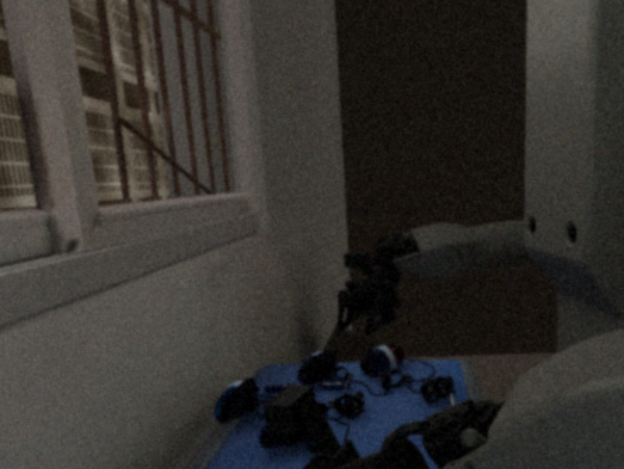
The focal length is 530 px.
the spot at column 335, row 388 z-depth (millimeters): 877
the spot at column 557, row 284 camera distance (millimeters): 751
direct distance the spot at column 595, row 281–the spot at column 557, row 284 (millimeters): 155
the spot at column 369, row 458 → the spot at column 321, row 419 length (millimeters): 50
depth at the spot at column 537, row 25 (millimeters): 704
farther from viewpoint the spot at column 369, row 458 vs the spot at column 595, row 281: spot at column 595, row 281
depth of the spot at column 564, row 31 (millimeters): 629
real distance the spot at column 564, row 31 to the spot at column 335, row 388 (millimeters): 623
